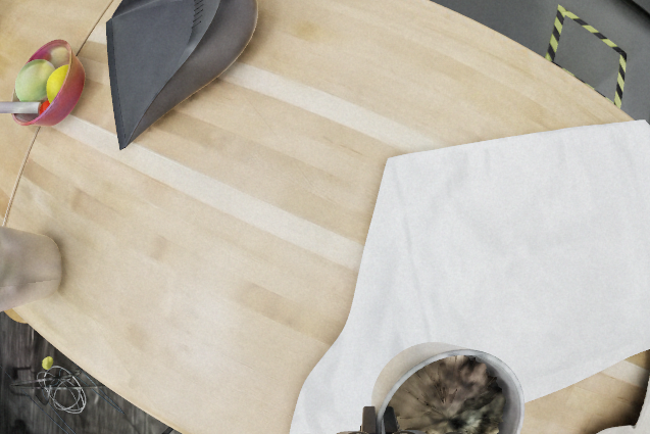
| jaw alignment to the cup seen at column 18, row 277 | left 0.367 m; up 0.067 m |
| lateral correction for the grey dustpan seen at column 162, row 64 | left |
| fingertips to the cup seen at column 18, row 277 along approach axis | 0.068 m |
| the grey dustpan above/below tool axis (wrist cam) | up 0.323 m |
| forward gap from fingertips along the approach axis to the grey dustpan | 0.143 m |
